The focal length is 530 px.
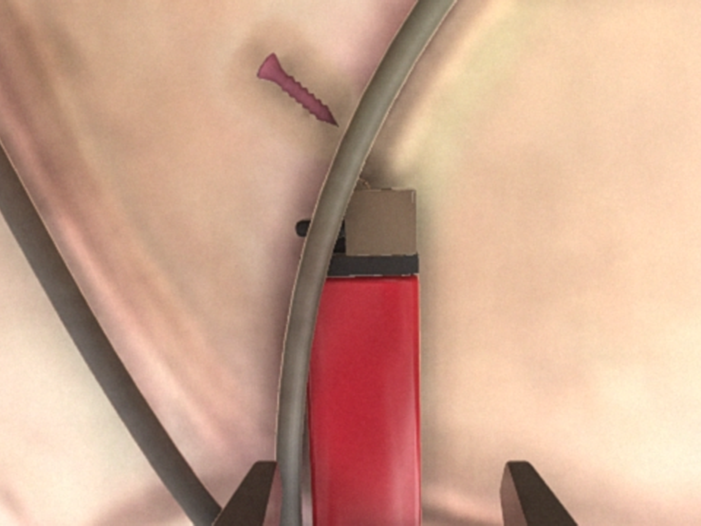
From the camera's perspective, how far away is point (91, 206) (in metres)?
0.116

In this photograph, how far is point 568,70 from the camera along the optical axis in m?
0.105

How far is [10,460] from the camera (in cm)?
12.8

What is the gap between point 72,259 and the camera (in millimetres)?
119

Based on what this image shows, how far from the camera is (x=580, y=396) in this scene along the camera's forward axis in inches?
4.57

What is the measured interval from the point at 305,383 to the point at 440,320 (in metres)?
0.032

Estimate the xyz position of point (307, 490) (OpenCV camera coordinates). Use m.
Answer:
(-0.010, 0.053, 0.124)

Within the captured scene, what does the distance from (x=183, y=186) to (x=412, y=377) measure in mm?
63

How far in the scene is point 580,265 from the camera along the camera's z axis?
0.364 feet

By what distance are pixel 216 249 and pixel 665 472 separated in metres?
0.112

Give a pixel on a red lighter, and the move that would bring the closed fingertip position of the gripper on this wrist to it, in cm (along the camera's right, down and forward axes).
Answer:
(378,393), offset (-0.2, -1.4, 0.7)

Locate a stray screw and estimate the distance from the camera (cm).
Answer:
[303, 95], 10.5 cm

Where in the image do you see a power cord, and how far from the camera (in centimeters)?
(145,427), 10.3 centimeters

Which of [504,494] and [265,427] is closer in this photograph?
[504,494]

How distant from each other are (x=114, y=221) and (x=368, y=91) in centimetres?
6.3

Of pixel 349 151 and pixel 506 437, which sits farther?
pixel 506 437

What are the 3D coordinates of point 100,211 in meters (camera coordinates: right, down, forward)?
(-0.054, -0.011, 0.116)

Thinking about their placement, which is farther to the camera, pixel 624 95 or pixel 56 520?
pixel 56 520

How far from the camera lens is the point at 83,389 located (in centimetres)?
12.4

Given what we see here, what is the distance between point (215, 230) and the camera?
0.115 metres
